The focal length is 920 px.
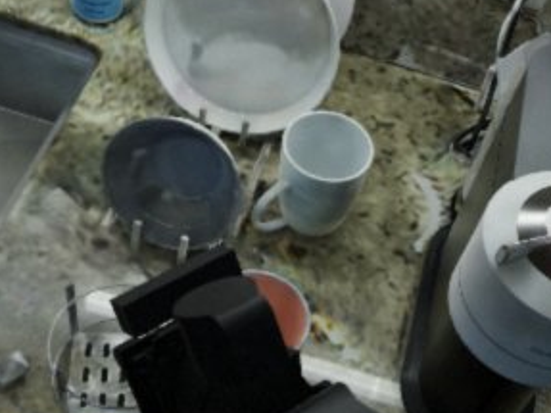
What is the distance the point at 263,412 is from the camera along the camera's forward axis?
22.58 inches

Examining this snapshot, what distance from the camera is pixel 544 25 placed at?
1.07 m

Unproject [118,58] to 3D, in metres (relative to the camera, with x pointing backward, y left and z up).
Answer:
(-1.126, 0.186, 0.175)

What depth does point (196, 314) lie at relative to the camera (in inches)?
22.74

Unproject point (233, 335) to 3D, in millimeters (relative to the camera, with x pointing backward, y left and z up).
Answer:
(-559, 25, -79)

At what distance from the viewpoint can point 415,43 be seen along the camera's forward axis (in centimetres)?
114.7

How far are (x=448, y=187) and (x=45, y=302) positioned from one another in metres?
0.47

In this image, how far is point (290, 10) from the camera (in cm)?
99.8

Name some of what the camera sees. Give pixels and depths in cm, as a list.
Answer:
- white plate (214,31): 103.1 cm
- metal dish rack (73,404): 84.4 cm
- white mug (342,150): 99.1 cm

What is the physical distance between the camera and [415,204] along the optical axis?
1047 mm

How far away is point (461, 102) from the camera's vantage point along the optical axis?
3.784ft

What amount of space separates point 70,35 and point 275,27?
0.28 m

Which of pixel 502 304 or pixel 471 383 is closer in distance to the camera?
pixel 502 304

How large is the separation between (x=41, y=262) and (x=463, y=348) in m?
0.44

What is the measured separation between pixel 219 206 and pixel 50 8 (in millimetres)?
388

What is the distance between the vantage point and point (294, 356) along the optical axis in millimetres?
582
